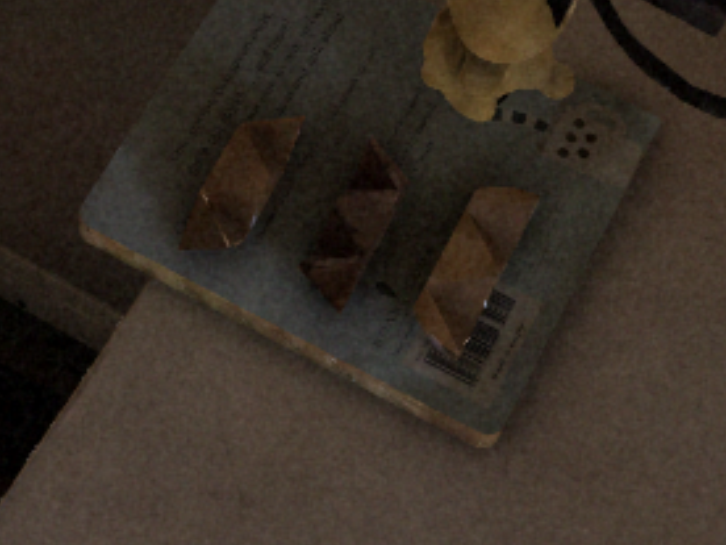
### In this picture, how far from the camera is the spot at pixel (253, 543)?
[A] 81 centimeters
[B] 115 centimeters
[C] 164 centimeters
A

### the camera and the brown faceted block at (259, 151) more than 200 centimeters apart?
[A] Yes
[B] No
B

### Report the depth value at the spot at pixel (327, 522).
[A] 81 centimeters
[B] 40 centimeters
A

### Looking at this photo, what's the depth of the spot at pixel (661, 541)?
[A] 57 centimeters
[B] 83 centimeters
B

